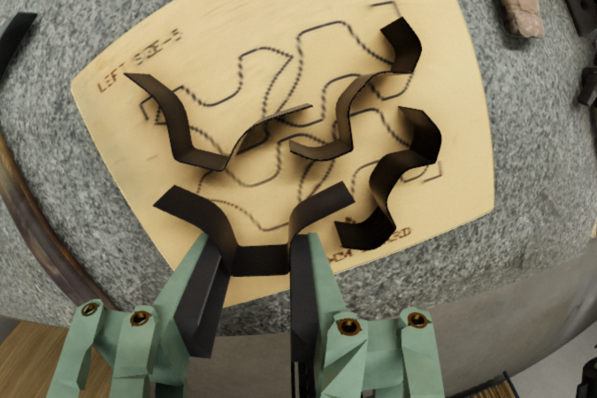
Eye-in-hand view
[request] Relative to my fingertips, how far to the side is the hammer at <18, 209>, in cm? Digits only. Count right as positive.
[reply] -18.8
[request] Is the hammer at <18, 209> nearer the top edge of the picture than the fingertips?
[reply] yes
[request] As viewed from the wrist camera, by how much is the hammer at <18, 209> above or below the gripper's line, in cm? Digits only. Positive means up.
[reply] 2.0
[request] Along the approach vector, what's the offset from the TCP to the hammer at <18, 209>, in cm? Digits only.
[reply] 1.7
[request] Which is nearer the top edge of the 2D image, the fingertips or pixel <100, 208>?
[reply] pixel <100, 208>
